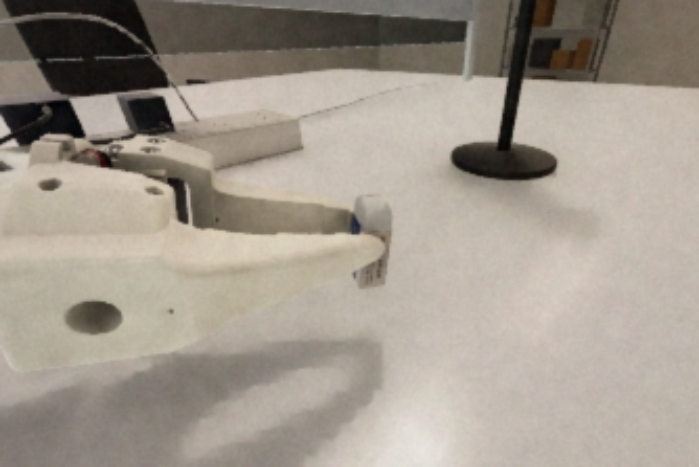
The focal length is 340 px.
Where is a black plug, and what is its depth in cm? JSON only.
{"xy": [139, 116], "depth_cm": 30.7}
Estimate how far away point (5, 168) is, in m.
0.10
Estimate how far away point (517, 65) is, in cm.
31.2
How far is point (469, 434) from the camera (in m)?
0.12
